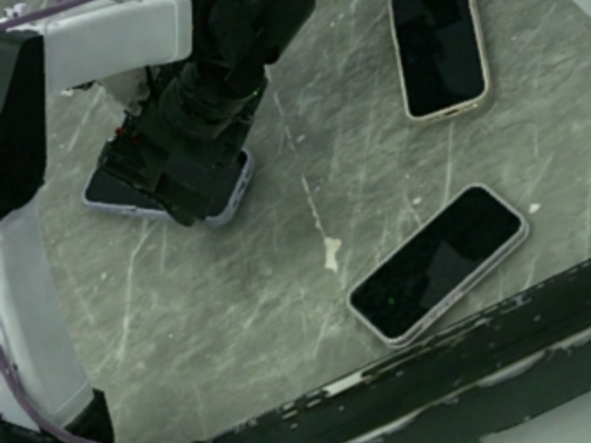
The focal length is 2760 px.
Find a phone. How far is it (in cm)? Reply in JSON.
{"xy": [434, 91], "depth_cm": 233.7}
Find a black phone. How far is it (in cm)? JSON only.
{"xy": [382, 306], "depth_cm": 222.4}
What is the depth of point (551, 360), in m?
2.148
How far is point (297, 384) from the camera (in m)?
2.227
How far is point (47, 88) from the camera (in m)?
1.981
